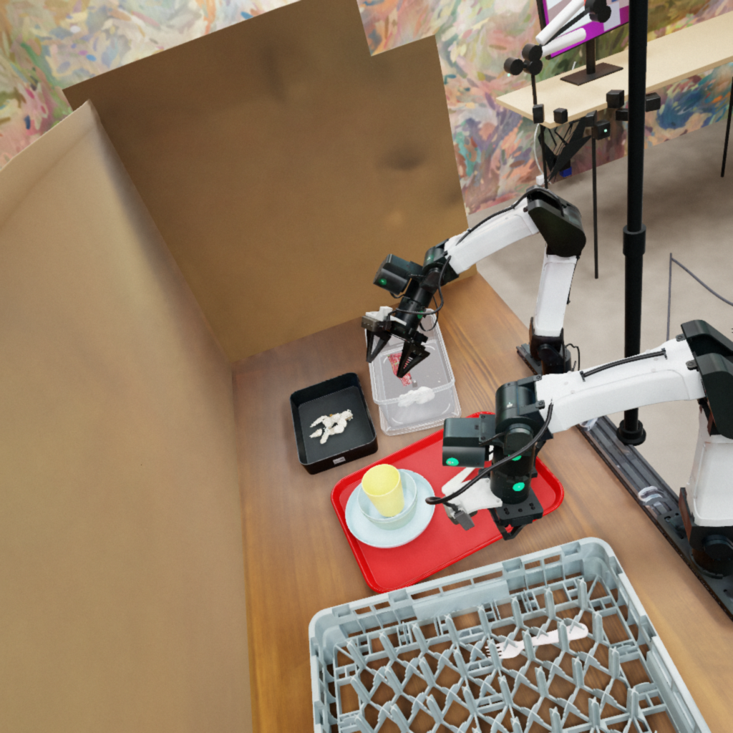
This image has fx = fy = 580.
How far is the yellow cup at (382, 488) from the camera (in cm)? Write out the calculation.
True size ≈ 10.1 cm
Edges: (378, 465), (387, 516)
Size in the image = √((387 − 378)² + (516 − 465)²) = 52 px
Depth = focal length × true size ÷ size in the image = 580 × 10.1 ÷ 52 = 112.7 cm
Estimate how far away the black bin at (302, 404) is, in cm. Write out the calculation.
True size ≈ 18.9 cm
Edges: (295, 435), (369, 410)
Size in the image = √((369 − 295)² + (435 − 410)²) = 78 px
Depth = focal length × true size ÷ size in the image = 580 × 18.9 ÷ 78 = 140.5 cm
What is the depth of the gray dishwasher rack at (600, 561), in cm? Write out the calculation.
True size ≈ 51.9 cm
Edges: (308, 634), (657, 634)
Size in the image = 657 − 308 = 349 px
Depth = focal length × true size ÷ size in the image = 580 × 51.9 ÷ 349 = 86.3 cm
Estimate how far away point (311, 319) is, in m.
1.715
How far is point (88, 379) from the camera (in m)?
0.801
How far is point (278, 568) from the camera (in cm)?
114.2
